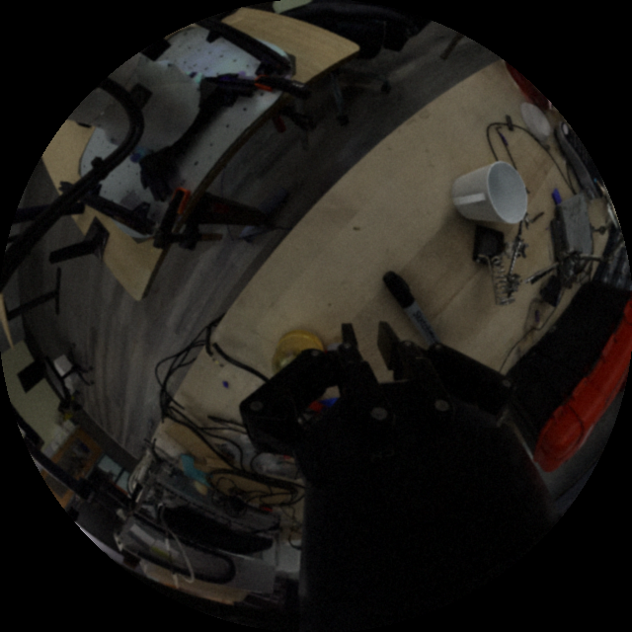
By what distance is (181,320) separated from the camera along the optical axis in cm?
127.7

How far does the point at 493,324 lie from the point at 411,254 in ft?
0.68

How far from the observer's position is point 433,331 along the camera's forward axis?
0.917 ft

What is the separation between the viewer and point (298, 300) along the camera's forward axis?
0.29 m

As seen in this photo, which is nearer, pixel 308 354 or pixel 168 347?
pixel 308 354

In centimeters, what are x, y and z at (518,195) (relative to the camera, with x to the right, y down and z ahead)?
(24.7, -14.7, 15.4)

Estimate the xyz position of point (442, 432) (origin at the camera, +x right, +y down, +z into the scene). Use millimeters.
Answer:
(46, 42, 62)

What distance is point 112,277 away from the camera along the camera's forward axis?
1.18m

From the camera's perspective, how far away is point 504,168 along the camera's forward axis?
0.474ft

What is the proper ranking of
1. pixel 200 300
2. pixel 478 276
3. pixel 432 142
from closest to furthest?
pixel 432 142 → pixel 478 276 → pixel 200 300

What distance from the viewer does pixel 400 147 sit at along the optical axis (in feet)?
0.69

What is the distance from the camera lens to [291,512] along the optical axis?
1.942ft

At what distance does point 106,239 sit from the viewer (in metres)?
0.30

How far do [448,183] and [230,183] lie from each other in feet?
3.68

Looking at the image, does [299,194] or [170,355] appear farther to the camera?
[170,355]

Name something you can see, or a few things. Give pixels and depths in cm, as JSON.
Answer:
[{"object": "marker", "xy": [426, 333], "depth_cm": 27.9}, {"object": "soldering stand", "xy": [487, 248], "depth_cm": 23.0}, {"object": "white mug", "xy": [500, 190], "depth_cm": 18.1}]

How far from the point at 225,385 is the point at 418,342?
0.33 m

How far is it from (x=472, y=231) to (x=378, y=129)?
105.0 cm
